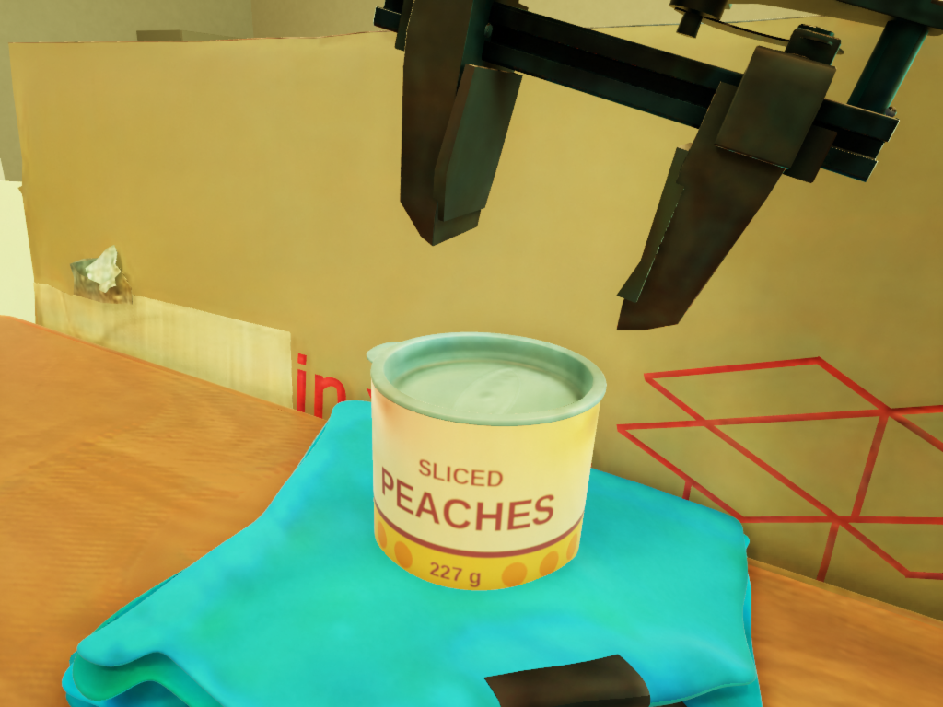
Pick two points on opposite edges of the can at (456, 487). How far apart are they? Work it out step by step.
Actual span ≈ 5.7 cm
Endpoints: (373, 480), (585, 500)
Span in pixels = √((585 − 373)² + (500 − 480)²) = 213 px
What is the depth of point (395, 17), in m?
0.130
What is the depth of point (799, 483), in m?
0.208
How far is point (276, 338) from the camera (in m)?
0.308
